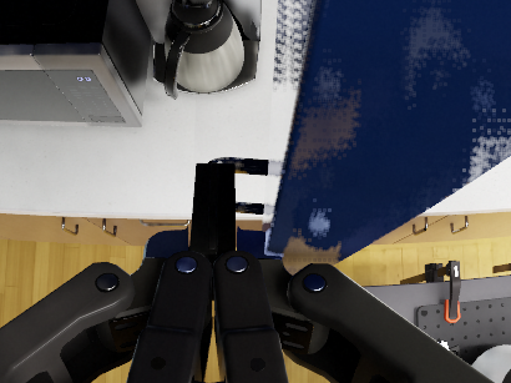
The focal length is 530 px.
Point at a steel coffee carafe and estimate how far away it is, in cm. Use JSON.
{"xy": [210, 66], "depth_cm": 94.2}
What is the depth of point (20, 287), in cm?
176.2
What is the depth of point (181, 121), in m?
1.022
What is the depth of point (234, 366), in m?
0.095
